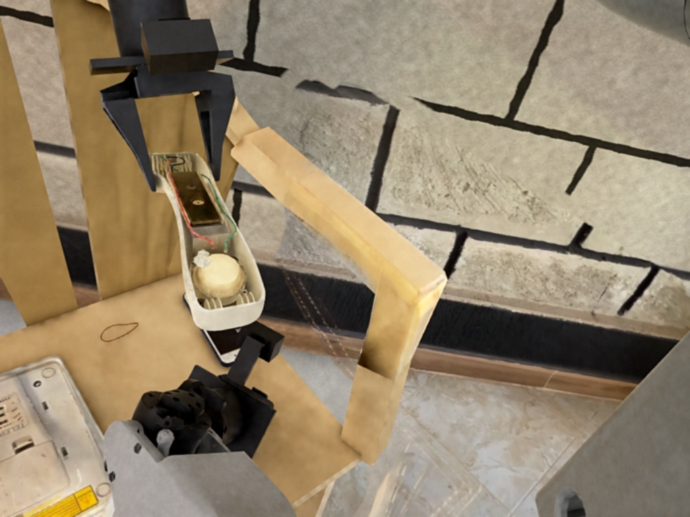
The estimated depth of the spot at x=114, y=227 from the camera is 27 inches.
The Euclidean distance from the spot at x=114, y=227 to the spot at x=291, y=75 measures 15 inches.
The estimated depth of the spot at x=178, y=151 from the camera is 27 inches.
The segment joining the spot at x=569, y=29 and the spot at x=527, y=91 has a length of 4 inches.
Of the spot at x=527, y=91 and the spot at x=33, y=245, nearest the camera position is the spot at x=33, y=245.
